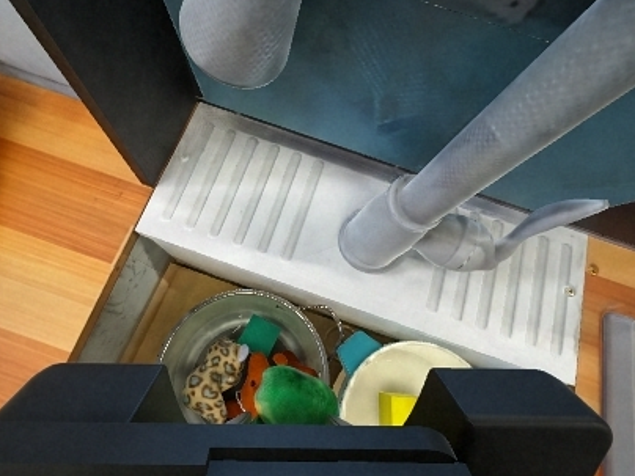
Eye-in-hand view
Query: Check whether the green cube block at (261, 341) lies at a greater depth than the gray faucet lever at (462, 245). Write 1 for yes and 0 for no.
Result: 1
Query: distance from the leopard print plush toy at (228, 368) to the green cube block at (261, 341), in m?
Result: 0.035
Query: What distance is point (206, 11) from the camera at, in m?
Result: 0.086
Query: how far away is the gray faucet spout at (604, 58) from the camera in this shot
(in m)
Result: 0.075
